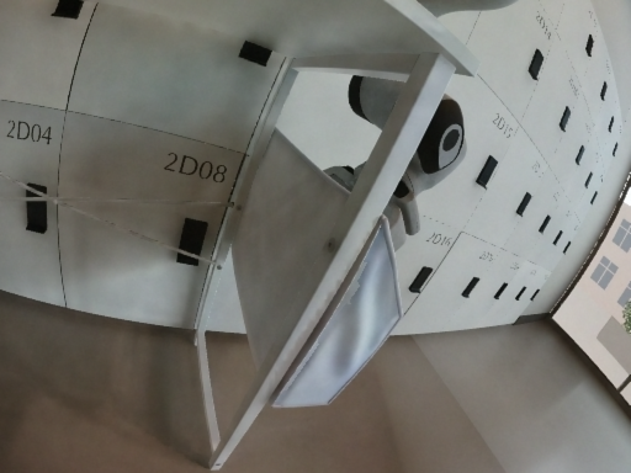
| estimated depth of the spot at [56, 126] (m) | 0.357 |
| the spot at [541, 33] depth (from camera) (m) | 0.571 |
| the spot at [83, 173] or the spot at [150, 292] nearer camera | spot at [83, 173] |
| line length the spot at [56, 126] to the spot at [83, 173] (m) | 0.114 |
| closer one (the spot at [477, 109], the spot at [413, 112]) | spot at [413, 112] |
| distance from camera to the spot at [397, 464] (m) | 0.601 |
